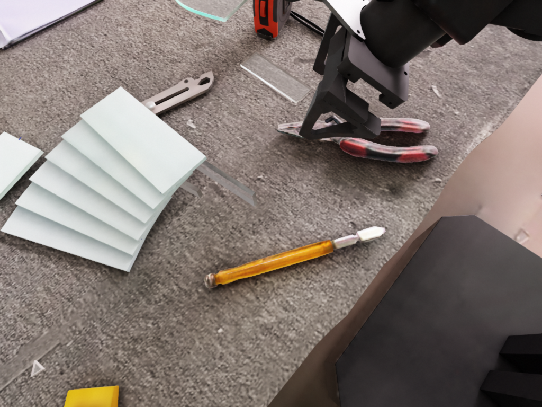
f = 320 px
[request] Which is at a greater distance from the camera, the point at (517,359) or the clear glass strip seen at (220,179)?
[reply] point at (517,359)
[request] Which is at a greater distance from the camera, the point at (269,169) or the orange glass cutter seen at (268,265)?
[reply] point at (269,169)
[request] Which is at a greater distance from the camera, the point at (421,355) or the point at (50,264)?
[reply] point at (421,355)
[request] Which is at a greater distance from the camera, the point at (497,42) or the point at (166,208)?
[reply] point at (497,42)
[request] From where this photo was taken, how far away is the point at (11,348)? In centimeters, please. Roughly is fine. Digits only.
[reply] 29
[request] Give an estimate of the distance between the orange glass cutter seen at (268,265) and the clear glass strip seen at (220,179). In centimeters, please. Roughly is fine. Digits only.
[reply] 11
